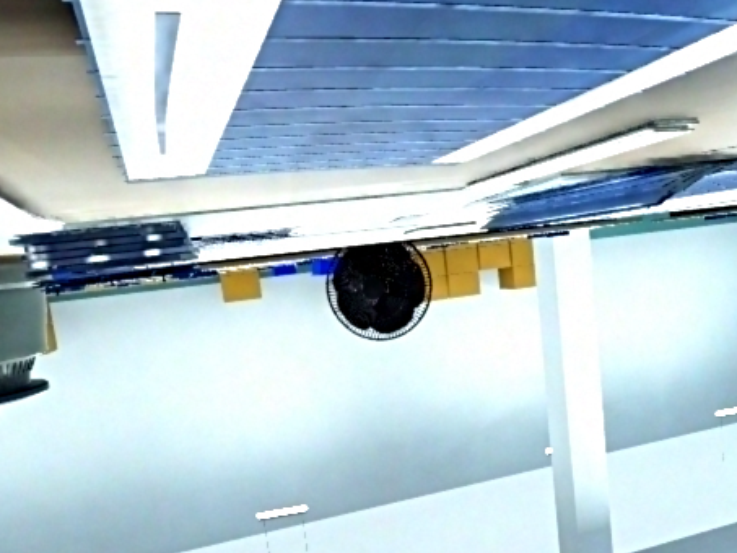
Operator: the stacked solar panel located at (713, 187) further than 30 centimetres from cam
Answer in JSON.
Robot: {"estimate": true}
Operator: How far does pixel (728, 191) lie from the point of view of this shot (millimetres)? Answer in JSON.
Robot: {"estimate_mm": 507}
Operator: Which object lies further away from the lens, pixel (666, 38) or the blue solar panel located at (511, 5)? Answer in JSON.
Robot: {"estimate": "pixel (666, 38)"}
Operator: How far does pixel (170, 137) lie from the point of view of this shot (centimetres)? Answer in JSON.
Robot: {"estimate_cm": 18.8}
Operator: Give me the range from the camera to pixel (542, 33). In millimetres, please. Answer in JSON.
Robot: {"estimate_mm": 136}
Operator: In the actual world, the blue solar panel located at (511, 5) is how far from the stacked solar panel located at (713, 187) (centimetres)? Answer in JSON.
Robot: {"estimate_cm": 47.2}
